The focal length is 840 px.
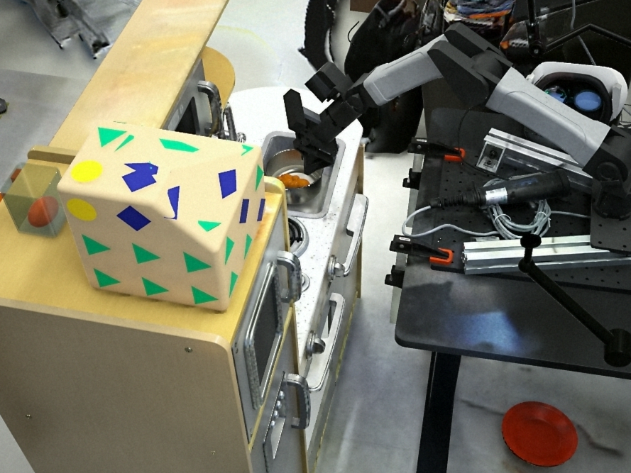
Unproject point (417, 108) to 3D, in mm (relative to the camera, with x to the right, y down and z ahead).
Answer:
(316, -397, 2596)

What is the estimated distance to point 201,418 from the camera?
1.119 meters

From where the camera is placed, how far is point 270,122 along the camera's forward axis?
194.4cm

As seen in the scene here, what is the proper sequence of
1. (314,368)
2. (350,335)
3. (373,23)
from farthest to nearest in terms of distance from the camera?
(373,23) > (350,335) > (314,368)

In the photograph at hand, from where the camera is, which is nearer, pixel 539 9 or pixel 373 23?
pixel 539 9

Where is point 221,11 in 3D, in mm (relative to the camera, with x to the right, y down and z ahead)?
(-168, -404, 1509)

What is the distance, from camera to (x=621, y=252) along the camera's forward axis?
1398 millimetres

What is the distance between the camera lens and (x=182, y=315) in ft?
3.364

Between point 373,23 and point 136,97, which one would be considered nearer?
point 136,97

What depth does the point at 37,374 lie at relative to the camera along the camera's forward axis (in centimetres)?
113.1

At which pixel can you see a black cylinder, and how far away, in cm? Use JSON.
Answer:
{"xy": [529, 186], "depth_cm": 149.4}

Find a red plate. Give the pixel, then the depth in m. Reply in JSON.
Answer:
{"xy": [522, 430], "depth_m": 1.997}

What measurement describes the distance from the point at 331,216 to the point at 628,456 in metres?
0.929

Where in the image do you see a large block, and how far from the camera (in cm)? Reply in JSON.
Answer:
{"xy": [162, 223], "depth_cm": 92.1}

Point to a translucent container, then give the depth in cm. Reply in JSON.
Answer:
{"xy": [25, 181], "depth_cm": 112.6}

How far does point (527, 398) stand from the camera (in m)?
2.082

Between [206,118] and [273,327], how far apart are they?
1.515 feet

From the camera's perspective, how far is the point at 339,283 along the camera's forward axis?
1.929 metres

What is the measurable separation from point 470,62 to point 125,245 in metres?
0.707

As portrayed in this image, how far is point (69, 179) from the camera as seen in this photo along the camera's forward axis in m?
0.927

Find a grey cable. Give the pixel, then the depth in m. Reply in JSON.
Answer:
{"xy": [541, 218], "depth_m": 1.475}

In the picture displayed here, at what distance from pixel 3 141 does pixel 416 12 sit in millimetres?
1411
